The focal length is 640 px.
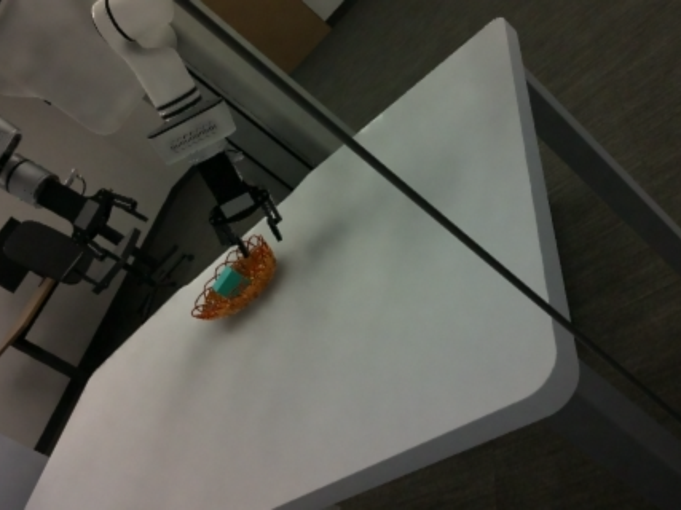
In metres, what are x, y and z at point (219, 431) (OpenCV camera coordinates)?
(-0.142, 0.206, 0.747)

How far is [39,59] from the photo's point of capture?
1.090m

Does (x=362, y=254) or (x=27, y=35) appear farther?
(x=27, y=35)

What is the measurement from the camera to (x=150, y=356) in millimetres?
1176

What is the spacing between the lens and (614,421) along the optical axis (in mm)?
469

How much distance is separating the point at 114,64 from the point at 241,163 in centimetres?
39.0

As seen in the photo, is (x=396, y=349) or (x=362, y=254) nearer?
(x=396, y=349)

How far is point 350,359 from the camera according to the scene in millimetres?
611

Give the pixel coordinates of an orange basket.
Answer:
[241,300]

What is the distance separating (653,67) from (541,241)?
155.4 centimetres

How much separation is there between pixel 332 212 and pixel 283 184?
581 millimetres

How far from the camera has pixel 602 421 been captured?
0.468 metres

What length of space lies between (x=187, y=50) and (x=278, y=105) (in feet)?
0.683

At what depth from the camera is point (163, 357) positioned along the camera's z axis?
43.49 inches

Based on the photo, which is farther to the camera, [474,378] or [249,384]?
[249,384]

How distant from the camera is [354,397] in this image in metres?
0.566

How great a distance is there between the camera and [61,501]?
1.081m

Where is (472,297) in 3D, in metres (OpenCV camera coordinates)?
(0.106, 0.034, 0.518)
